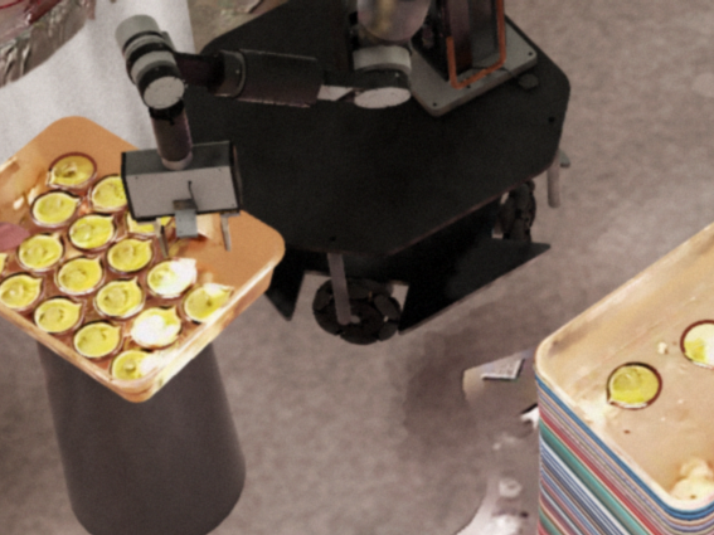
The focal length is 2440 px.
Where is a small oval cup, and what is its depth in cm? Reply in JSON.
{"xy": [161, 280], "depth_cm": 324.6}
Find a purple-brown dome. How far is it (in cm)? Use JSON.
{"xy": [15, 236], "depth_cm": 330.8}
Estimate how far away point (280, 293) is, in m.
3.666
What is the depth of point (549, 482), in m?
3.226
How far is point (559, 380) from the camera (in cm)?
309.7
